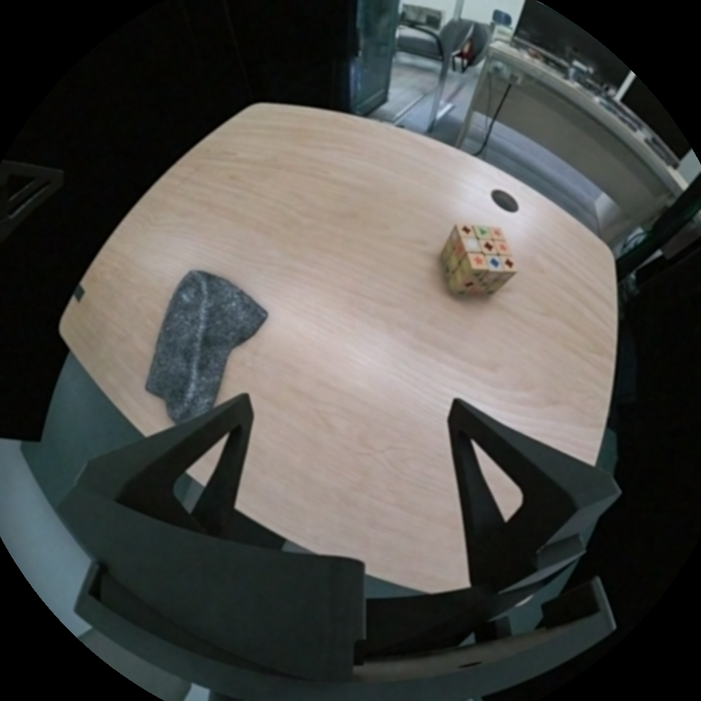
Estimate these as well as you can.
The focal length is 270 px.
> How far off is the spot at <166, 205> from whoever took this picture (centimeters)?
The depth is 32 centimeters.
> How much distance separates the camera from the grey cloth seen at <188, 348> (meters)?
The depth is 0.24 meters.
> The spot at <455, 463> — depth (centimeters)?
It's 10 centimeters away.
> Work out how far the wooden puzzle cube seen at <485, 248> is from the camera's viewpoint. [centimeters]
Roughly 23 centimeters from the viewpoint.
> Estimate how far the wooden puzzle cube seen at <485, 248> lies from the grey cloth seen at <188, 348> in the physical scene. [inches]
About 12 inches, straight-line.
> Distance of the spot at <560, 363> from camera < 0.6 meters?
yes
